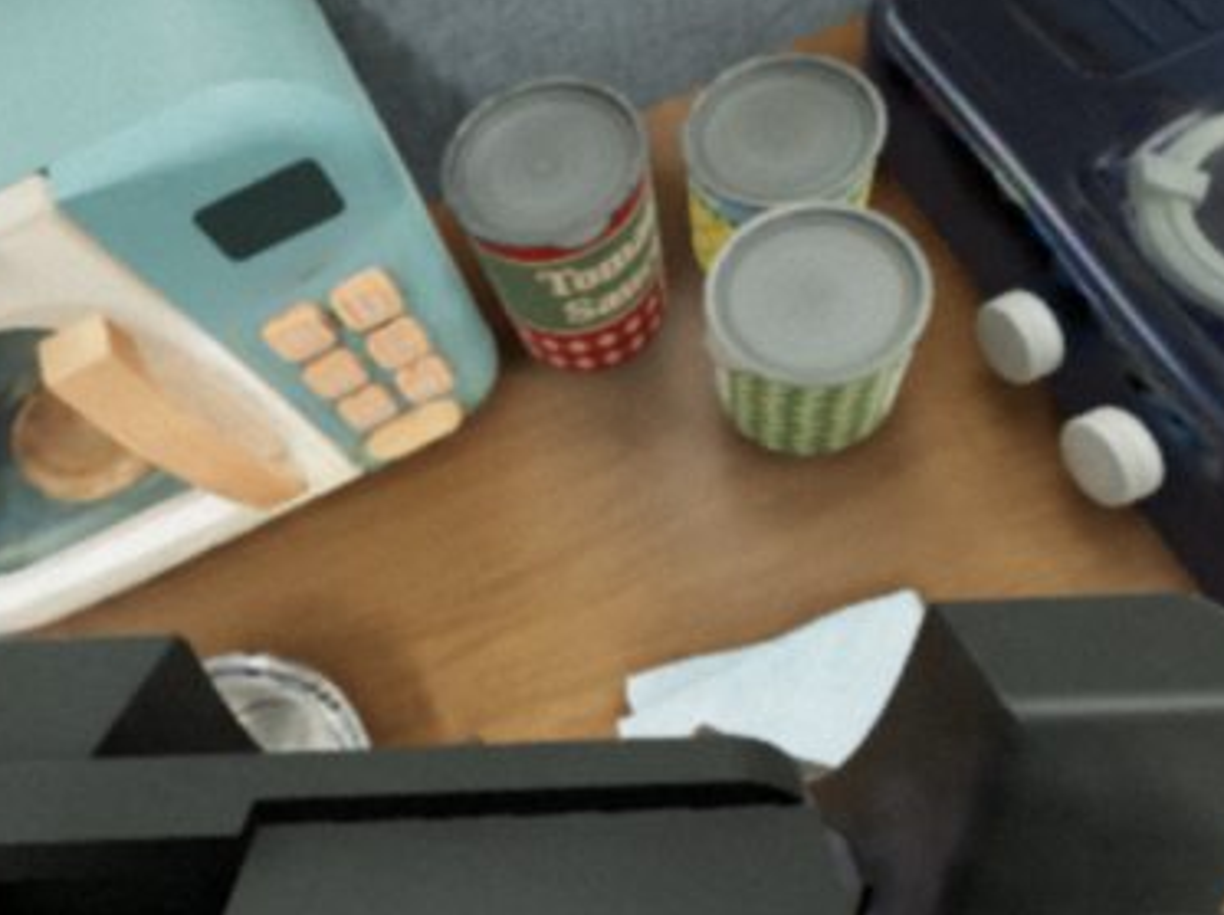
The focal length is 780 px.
What is the maximum extent of the tomato sauce can seen at 562,175? Use a full sentence. Lengthwise, the tomato sauce can seen at 562,175 comes in at around 9.7cm.
Tell me the distance between the camera and the tomato sauce can seen at 562,175. Use a full sentence. The depth of the tomato sauce can seen at 562,175 is 23.4cm.
Depth reading at the teal toy microwave seen at 77,106? Use a full sentence. Seen from the camera, the teal toy microwave seen at 77,106 lies at a depth of 16.8cm.
